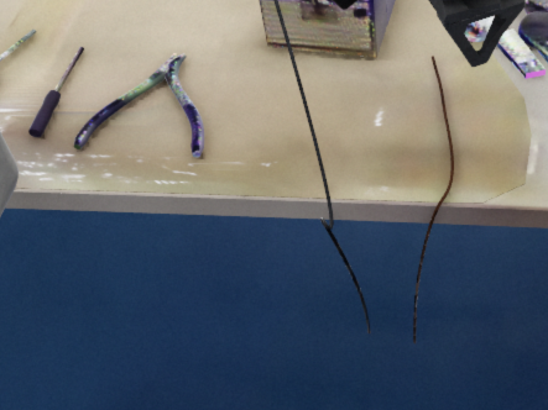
(1) distance from camera to the small whitish rectangular block at (530, 63)? Answer in millimeters.
Solution: It's roughly 830 millimeters from the lens.
(2) Camera distance of the surface at (142, 9)? Answer in millimeters.
Solution: Looks like 979 millimeters.
(3) Could you check which is nearer to the camera, the surface at (412, 56) or the surface at (339, 3)?
Solution: The surface at (339, 3), by the look of it.
(4) Tell me how far into the scene the surface at (427, 19) sits, measured from the camera. Answer in millimeters.
Solution: Looks like 907 millimeters.
